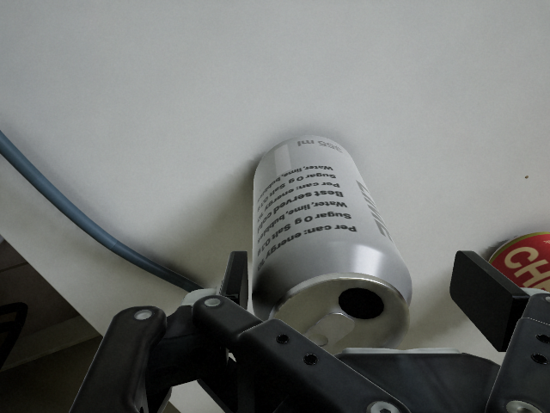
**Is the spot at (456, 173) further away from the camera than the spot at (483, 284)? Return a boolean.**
True

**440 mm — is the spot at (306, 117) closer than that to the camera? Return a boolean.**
True

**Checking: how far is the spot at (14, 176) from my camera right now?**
236 mm

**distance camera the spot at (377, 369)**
87 mm

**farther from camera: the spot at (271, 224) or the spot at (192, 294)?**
The spot at (271, 224)

